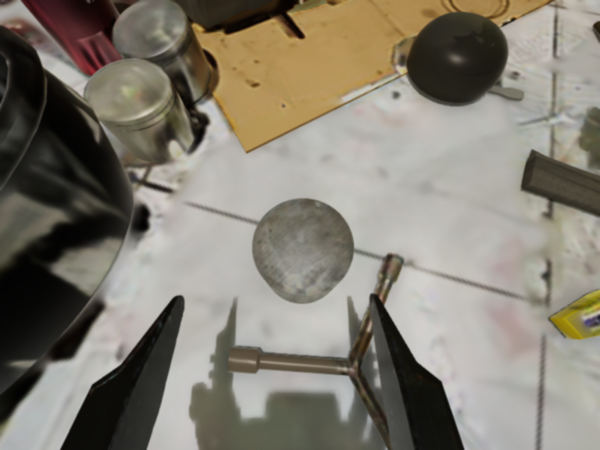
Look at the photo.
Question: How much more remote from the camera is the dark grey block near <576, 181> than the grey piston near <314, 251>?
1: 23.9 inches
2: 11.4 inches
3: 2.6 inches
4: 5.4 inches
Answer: 3

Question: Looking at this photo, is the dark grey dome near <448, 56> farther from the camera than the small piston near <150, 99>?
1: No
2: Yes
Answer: 2

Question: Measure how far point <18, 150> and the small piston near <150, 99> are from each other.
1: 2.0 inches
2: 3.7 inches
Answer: 2

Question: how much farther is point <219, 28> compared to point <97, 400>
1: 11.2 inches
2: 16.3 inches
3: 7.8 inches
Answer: 3

